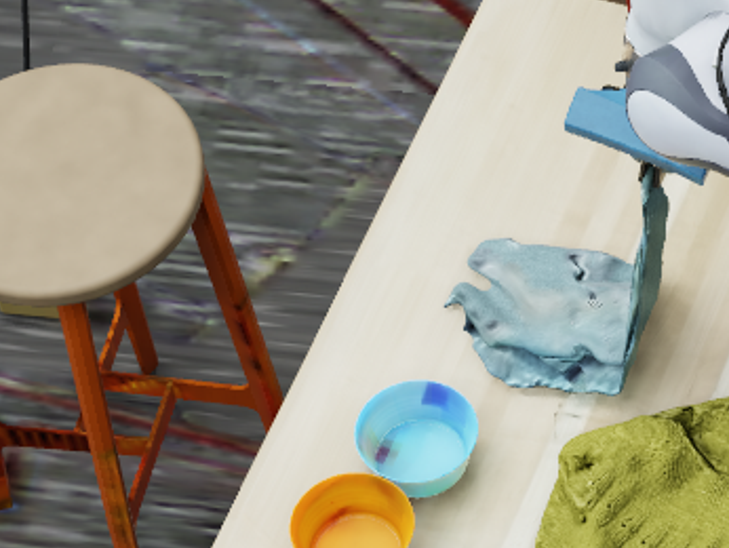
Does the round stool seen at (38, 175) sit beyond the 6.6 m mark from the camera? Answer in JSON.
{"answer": false}
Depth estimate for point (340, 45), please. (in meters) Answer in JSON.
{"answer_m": 5.20}
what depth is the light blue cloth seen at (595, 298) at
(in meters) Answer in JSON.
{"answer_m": 3.70}
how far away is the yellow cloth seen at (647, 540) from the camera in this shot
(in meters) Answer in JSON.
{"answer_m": 3.54}
